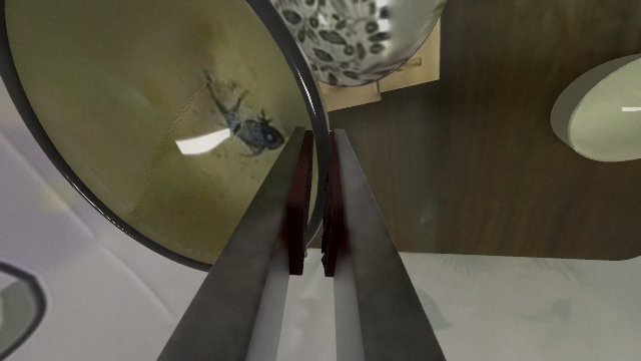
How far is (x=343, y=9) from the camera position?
0.556ft

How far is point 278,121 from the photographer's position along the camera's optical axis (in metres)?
0.097

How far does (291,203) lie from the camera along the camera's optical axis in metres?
0.036

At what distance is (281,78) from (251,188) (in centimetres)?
6.0

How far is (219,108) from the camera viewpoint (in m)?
0.105

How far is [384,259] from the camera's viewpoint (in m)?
0.026

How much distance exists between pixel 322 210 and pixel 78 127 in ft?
0.355

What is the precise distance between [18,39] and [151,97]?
38 millimetres

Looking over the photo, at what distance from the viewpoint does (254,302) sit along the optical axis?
0.068 ft

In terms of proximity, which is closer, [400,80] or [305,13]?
[305,13]

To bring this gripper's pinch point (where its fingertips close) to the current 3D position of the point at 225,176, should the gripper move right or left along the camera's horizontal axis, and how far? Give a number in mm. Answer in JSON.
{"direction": "left", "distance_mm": 54}

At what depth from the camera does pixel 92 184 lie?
0.293ft

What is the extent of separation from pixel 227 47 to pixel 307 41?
0.347ft

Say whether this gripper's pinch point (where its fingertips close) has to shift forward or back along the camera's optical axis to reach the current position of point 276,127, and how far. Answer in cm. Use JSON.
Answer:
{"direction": "forward", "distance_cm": 2.2}

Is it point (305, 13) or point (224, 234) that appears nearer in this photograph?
point (224, 234)

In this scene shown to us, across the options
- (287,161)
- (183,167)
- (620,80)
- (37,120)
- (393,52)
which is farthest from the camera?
(620,80)

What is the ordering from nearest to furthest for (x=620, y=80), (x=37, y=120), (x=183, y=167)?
(x=37, y=120), (x=183, y=167), (x=620, y=80)

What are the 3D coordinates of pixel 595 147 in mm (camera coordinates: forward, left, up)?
(242, -326, 39)

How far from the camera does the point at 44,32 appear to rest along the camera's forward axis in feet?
0.214

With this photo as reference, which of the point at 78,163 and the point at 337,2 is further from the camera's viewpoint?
the point at 337,2

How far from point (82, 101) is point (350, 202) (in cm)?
11.8

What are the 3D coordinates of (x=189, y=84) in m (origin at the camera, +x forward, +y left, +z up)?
(0.098, 0.063, 0.046)

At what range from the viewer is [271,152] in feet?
0.350

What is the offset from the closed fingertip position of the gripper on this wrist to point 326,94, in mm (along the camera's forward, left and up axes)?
(136, -7, 81)

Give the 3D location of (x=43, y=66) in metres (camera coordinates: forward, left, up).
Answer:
(0.070, 0.095, 0.039)

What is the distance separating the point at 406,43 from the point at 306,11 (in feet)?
0.272

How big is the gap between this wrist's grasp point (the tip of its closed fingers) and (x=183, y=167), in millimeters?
85
